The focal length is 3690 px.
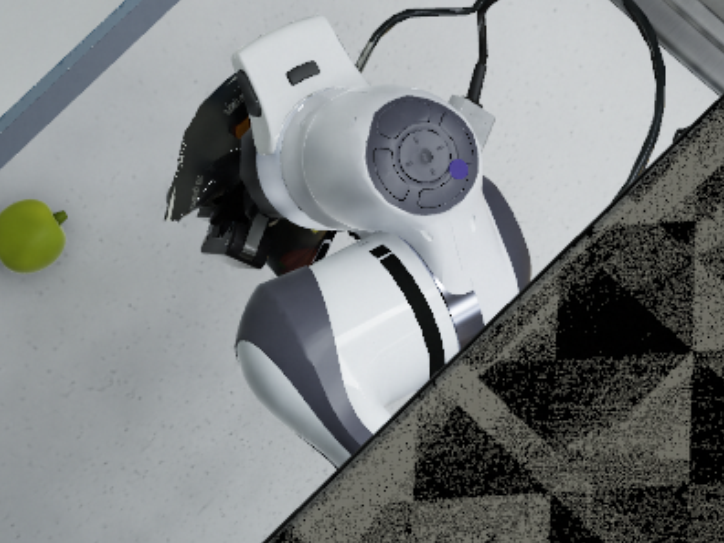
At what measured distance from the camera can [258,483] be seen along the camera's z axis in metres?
2.95

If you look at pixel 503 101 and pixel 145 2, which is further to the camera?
pixel 503 101

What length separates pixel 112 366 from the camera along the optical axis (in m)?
2.99

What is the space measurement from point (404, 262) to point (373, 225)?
28 millimetres

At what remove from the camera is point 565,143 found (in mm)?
3020

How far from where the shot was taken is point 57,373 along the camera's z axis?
2.99 meters

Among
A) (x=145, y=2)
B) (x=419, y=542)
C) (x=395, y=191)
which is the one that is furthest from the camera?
(x=145, y=2)

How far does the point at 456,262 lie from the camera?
217.1 cm

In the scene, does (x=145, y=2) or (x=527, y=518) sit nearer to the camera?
(x=527, y=518)

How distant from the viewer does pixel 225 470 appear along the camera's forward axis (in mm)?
2958

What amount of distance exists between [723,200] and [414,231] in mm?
990

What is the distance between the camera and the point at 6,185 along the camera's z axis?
3.04 m

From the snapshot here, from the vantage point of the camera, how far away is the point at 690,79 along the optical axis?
3.03 meters

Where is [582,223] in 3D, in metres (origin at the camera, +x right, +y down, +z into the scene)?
(0.179, -0.039, 3.000)

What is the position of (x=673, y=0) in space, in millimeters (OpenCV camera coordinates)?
(258, -224, 3055)

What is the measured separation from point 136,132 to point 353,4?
0.21 meters

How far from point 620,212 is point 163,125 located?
1.89 meters
